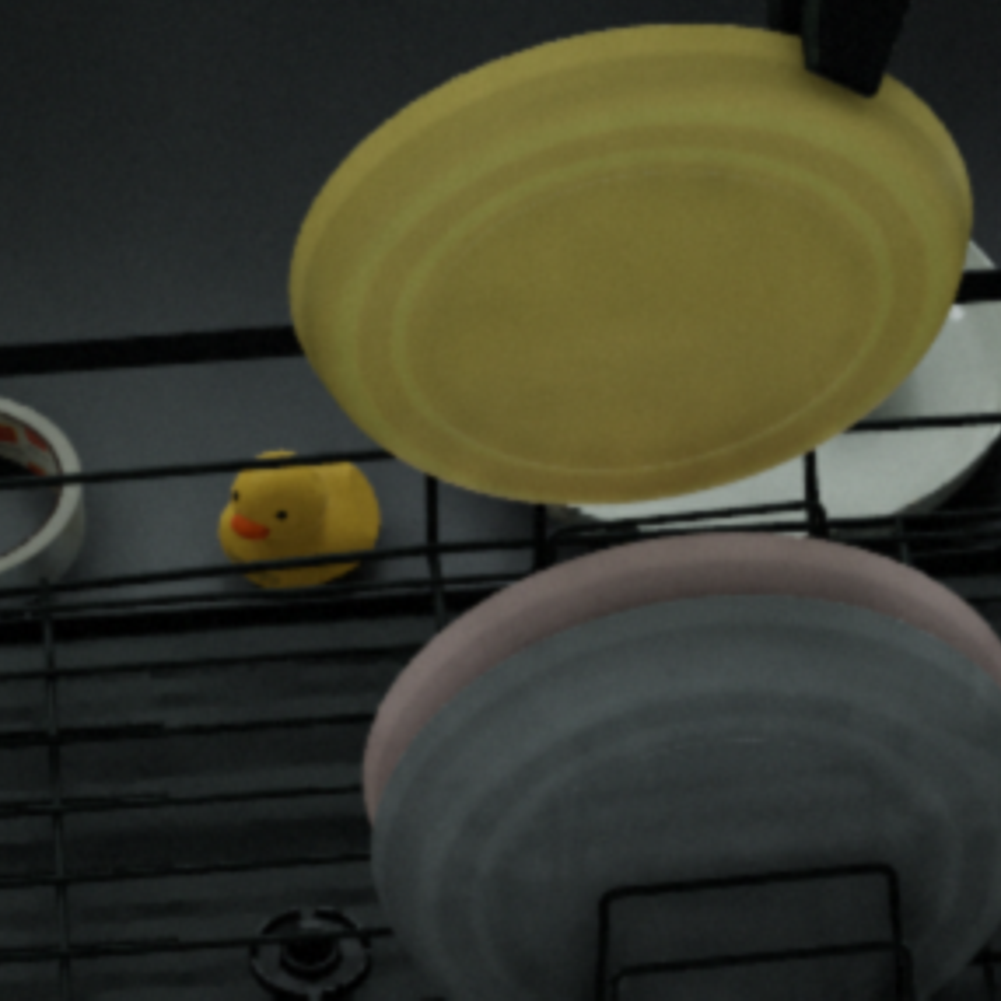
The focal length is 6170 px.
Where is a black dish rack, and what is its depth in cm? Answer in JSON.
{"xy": [110, 358], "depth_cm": 183.1}
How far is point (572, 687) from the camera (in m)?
1.625
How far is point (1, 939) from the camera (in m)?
1.799
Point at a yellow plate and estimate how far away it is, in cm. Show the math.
Pixel: (509, 278)
Edges: (291, 264), (965, 264)
Size in pixels = 965 - 291 = 674 px
True size ≈ 17.9 cm
Depth = focal length * true size / size in pixels = 6170 * 17.9 / 674 = 163.9 cm
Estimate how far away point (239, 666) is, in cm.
188.0
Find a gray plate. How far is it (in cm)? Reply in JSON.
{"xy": [796, 754], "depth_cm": 163.9}
